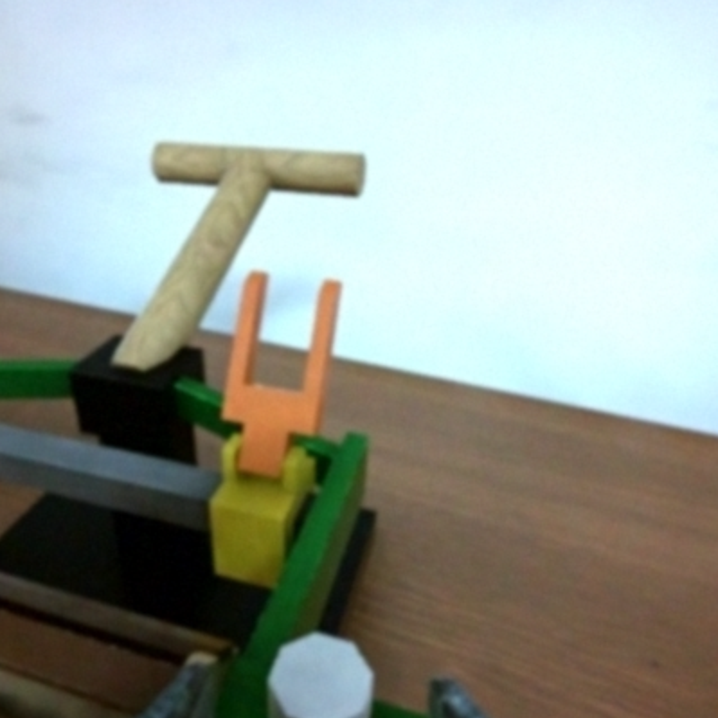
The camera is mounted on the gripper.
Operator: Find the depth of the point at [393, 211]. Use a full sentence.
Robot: From the lens, the point at [393, 211] is about 0.452 meters away.
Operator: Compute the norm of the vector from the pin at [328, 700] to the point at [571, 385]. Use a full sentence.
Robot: The pin at [328, 700] and the point at [571, 385] are 0.411 meters apart.
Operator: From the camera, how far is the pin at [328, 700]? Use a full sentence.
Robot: In camera coordinates, the pin at [328, 700] has a depth of 0.086 meters.
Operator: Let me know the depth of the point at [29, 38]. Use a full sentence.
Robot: The point at [29, 38] sits 0.485 meters from the camera.
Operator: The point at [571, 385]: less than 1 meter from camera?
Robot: yes
